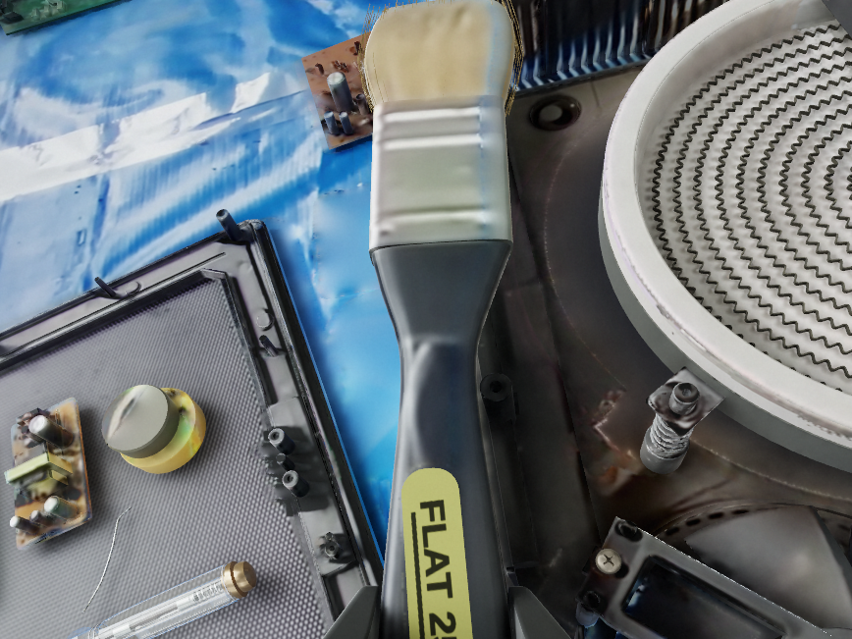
[request] Sideways, where's the short round container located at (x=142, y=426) compared to the fingertips (centimetres)? Return JSON. Use signs: + is right.
[reply] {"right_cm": -12}
[request] How much further along its pointing direction must the tool tip go to reach the level of the short round container (centimetres)? Return JSON.
[reply] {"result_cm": 16}
[request] The clear screwdriver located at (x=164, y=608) closer than 40 cm to the fingertips? Return JSON.
[reply] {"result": true}
[request] What lateral offset separates the small brown circuit board located at (x=56, y=454) from the gripper's fingertips (centimetres)? Return JSON. Count right as positive.
[reply] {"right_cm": -17}
